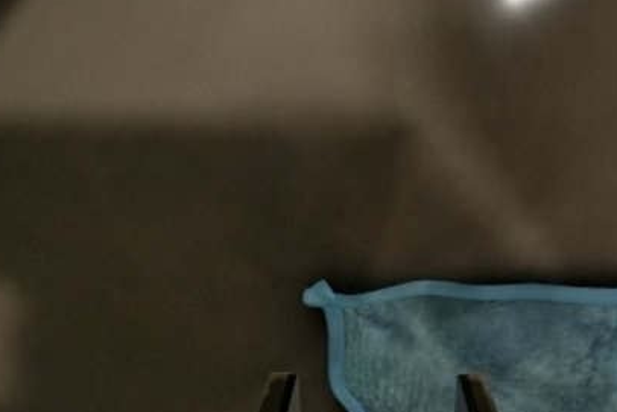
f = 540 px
gripper advance to level with point (x=18, y=269) (cm)	3
point (x=376, y=350) depth (cm)	16
Tool tip up/down in camera frame to point (x=18, y=269)	up
Wrist image vertical direction from the gripper axis for point (x=204, y=277)	up
point (x=18, y=269) left-right relation to gripper	left
